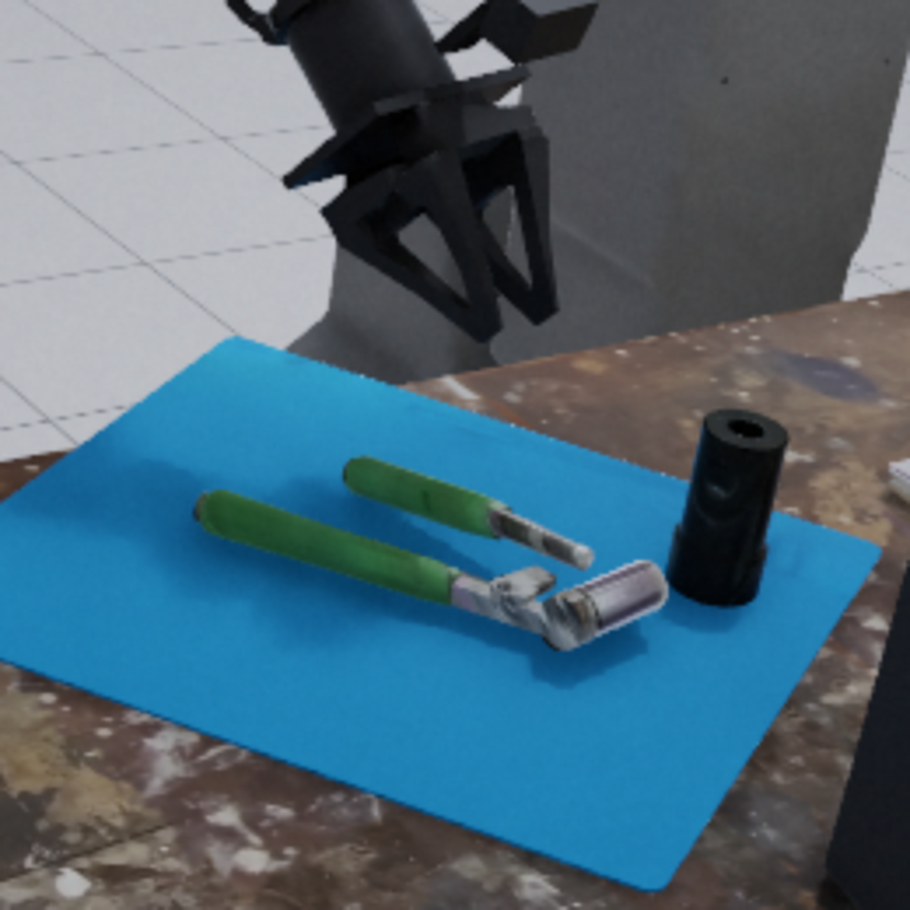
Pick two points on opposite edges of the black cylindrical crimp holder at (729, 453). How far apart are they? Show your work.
Actual size ≈ 8.9 cm
Edge pixels: (708, 605), (747, 410)
Size in the image = √((747 − 708)² + (605 − 410)²) = 199 px
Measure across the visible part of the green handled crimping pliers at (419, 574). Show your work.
Actual size ≈ 17.4 cm
Edge pixels: (256, 547), (647, 613)
Size in the image = √((647 − 256)² + (613 − 547)²) = 397 px
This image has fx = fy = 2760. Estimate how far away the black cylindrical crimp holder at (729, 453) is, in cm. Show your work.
Depth = focal length × actual size ÷ size in the image = 2760 × 8.9 ÷ 199 = 123.4 cm
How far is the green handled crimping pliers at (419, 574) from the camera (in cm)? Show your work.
Depth = focal length × actual size ÷ size in the image = 2760 × 17.4 ÷ 397 = 121.0 cm
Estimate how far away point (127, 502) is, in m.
1.226
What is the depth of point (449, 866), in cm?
104.1
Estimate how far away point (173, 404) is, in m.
1.313
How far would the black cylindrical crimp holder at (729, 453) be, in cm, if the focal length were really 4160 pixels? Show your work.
Depth = focal length × actual size ÷ size in the image = 4160 × 8.9 ÷ 199 = 186.1 cm
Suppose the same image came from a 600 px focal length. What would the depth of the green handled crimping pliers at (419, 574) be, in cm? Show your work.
Depth = focal length × actual size ÷ size in the image = 600 × 17.4 ÷ 397 = 26.3 cm
